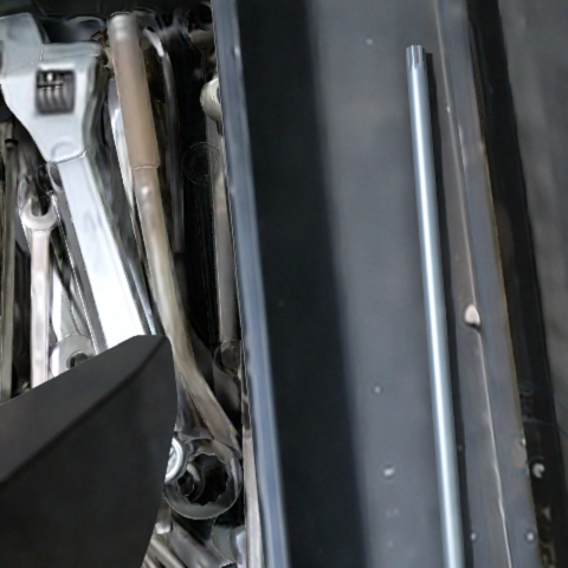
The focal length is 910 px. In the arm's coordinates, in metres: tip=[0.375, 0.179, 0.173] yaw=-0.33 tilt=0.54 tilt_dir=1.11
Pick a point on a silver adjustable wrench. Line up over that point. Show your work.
Silver adjustable wrench: at (39, 90)
Spot straight below the gripper: (350, 395)
Error right in the picture ~ -0.147 m
Error up in the picture ~ 0.149 m
Picture right, in the arm's axes = (cos(yaw), sin(yaw)) = (cos(-0.33), sin(-0.33)) = (0.946, -0.324)
Picture up, in the arm's axes = (-sin(yaw), cos(yaw)) = (0.324, 0.946)
Move = error right * picture right + error up * picture up = -0.147 * (0.946, -0.324) + 0.149 * (0.324, 0.946) = (-0.091, 0.189) m
Target = tip + move = (0.375, 0.179) + (-0.091, 0.189) = (0.284, 0.368) m
Distance to move = sqrt((-0.091)**2 + 0.189**2) = 0.210 m
Lined up before moving (within 0.02 m)? 0.210 >= 0.02, so no
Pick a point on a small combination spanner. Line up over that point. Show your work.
Small combination spanner: at (38, 288)
Spot straight below the gripper: (350, 395)
Error right in the picture ~ -0.146 m
Error up in the picture ~ 0.053 m
Picture right, in the arm's axes = (cos(yaw), sin(yaw)) = (cos(-0.33), sin(-0.33)) = (0.946, -0.324)
Picture up, in the arm's axes = (-sin(yaw), cos(yaw)) = (0.324, 0.946)
Move = error right * picture right + error up * picture up = -0.146 * (0.946, -0.324) + 0.053 * (0.324, 0.946) = (-0.121, 0.097) m
Target = tip + move = (0.375, 0.179) + (-0.121, 0.097) = (0.254, 0.276) m
Distance to move = sqrt((-0.121)**2 + 0.097**2) = 0.155 m
Lined up before moving (within 0.02 m)? 0.155 >= 0.02, so no
